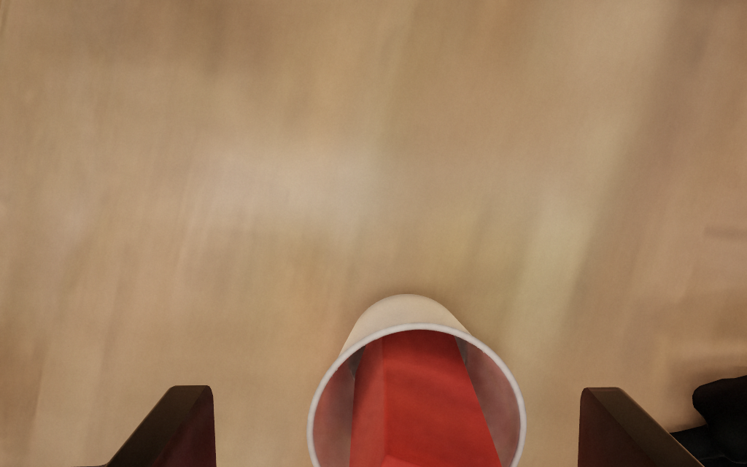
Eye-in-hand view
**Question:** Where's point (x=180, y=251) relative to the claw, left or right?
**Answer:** Left.

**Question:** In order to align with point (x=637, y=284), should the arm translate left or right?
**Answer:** Right.

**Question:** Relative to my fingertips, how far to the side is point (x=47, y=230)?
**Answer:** Left: 6.2 inches.

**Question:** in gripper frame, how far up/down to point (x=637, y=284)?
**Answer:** Down: 0.7 inches.

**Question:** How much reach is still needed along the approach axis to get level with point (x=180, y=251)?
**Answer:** Around 8.2 inches.

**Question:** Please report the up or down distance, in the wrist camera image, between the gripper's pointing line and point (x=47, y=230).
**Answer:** Up: 0.3 inches.

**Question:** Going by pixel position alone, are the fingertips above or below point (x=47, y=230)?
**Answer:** Below.

